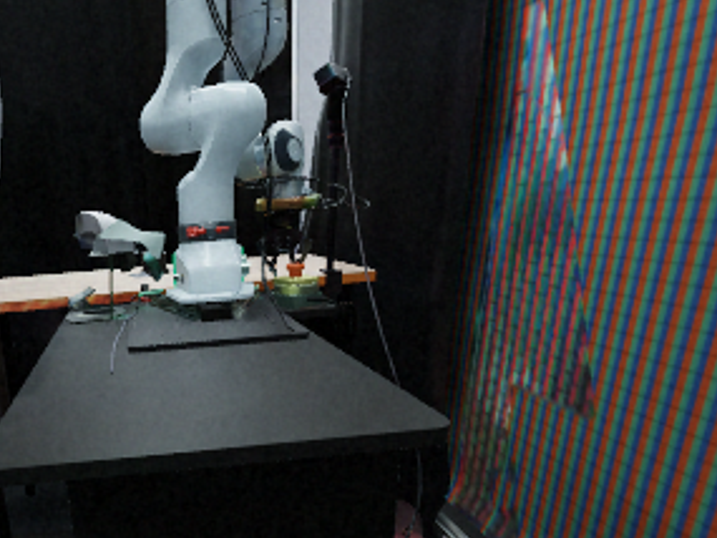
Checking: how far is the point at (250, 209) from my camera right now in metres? 2.38
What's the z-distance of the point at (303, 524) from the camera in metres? 0.66
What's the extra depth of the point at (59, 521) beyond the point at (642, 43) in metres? 0.28
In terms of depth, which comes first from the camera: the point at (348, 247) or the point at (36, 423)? point at (36, 423)
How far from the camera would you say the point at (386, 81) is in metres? 1.88
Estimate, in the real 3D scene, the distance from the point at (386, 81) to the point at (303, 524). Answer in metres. 1.47
